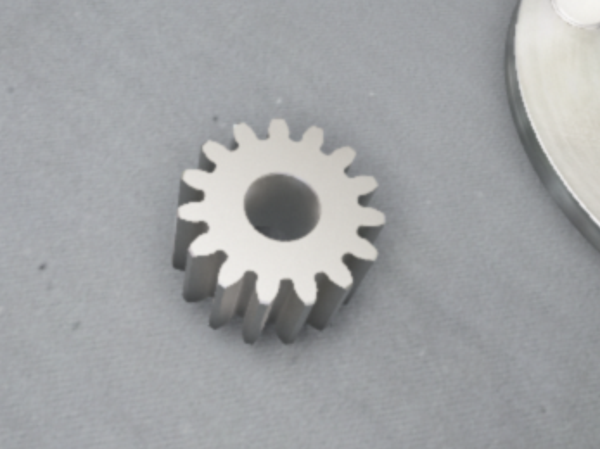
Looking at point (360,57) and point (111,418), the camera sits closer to point (111,418).
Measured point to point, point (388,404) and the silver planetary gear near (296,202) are 4.7 centimetres apart.
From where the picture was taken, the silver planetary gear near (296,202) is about 18.0 centimetres away.
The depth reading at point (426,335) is 18.9 centimetres.
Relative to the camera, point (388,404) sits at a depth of 18.1 centimetres.
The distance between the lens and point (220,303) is 16.6 centimetres.
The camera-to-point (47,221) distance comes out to 18.5 centimetres.
